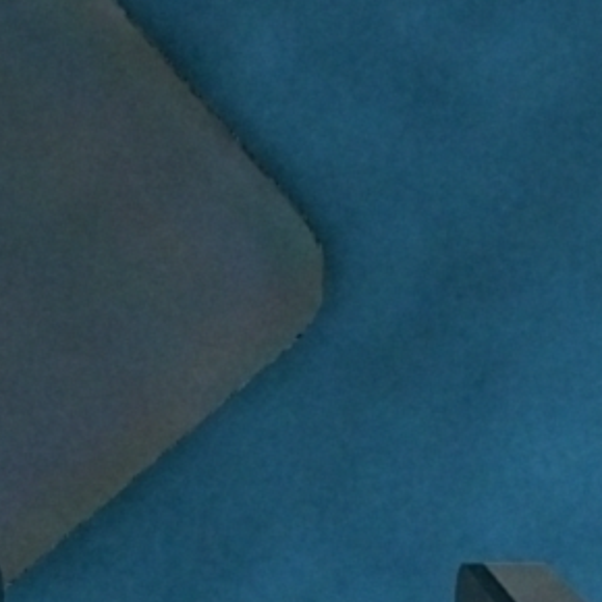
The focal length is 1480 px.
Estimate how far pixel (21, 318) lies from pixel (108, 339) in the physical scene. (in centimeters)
1 cm
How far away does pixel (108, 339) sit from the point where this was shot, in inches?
7 in
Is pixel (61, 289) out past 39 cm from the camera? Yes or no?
no
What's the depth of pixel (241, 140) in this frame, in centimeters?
19 cm
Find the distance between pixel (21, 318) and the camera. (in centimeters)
19 cm
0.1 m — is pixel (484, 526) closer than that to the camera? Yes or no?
no
